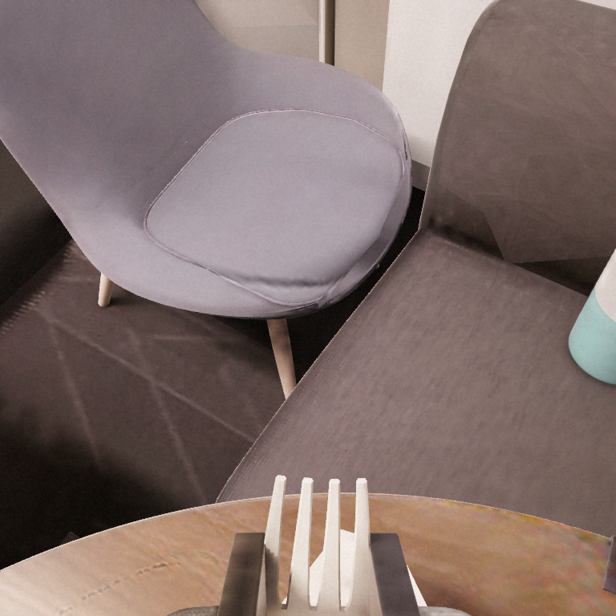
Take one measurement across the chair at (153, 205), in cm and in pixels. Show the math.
Real span ≈ 68.3 cm
Endpoints: (103, 306), (235, 44)
Span in pixels = √((235 - 103)² + (306 - 44)²) = 293 px
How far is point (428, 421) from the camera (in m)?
1.091
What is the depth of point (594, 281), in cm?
123.7
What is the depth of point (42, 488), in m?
1.479
